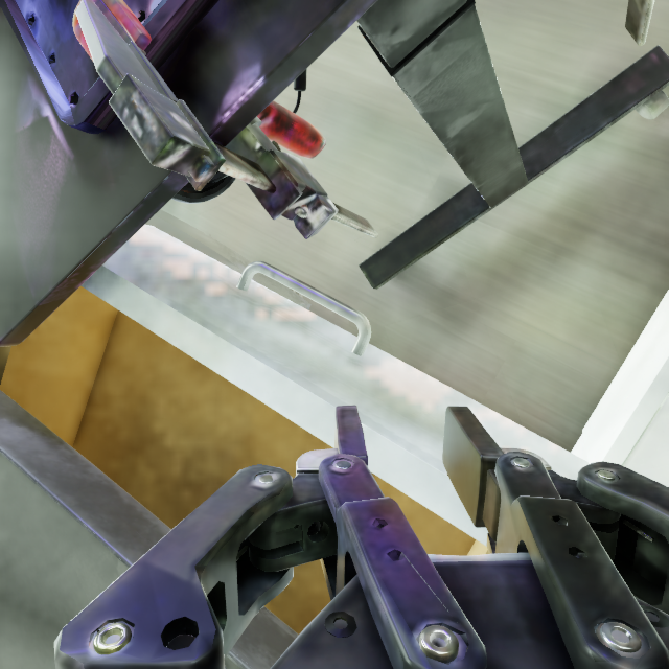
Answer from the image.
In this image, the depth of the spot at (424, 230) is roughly 0.955 m.
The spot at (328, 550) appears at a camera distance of 0.120 m.
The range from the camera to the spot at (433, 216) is 0.947 m.
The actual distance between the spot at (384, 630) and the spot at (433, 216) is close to 0.929 m.
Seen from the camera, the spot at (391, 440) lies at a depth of 0.240 m.
